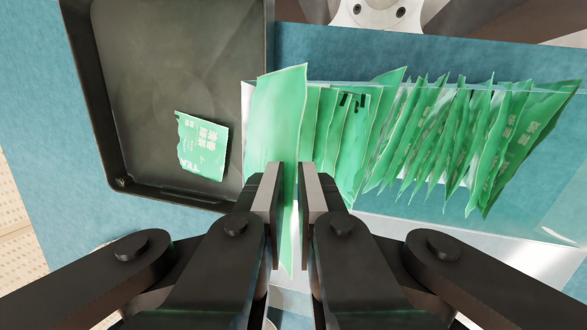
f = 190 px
relative depth the spot at (182, 181) wrt the spot at (401, 305) = 10.8 inches
Euclidean the green sachet seen at (431, 158)–the spot at (155, 191) = 14.4 inches
depth to the green sachet seen at (431, 158) = 5.5 inches
far object the spot at (26, 308) vs the spot at (260, 79) = the spot at (260, 79)
